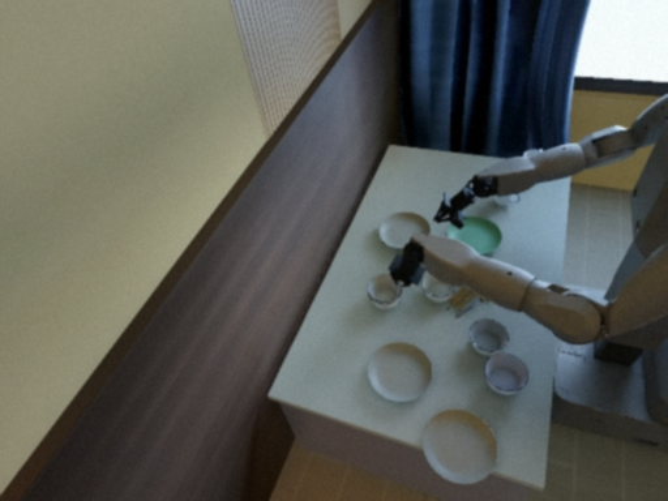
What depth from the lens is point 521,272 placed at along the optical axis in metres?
1.12

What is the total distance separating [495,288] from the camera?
3.672 ft

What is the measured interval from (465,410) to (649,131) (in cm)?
96.5

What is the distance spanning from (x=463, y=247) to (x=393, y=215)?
0.61 meters

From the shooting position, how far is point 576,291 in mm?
1051

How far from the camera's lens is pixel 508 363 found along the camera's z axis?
1.35 m

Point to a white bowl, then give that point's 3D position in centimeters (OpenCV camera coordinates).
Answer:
(489, 337), at (48.5, 27.0, 143.3)

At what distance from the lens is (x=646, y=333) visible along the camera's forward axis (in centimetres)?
139.5

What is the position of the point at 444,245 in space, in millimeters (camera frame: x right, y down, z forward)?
(293, -12, 1222)

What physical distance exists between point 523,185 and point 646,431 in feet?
2.91

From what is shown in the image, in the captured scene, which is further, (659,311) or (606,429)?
(606,429)

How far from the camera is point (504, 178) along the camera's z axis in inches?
58.44

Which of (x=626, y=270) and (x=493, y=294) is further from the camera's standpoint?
(x=626, y=270)

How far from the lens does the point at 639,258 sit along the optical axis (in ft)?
4.18

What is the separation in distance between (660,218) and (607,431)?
86.8cm

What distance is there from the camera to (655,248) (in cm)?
114.4

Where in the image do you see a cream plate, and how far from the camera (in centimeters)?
[398, 372], 139.2 centimeters

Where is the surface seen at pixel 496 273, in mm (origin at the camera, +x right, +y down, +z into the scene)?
(397, 56, 1125)

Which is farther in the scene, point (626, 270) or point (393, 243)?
point (393, 243)
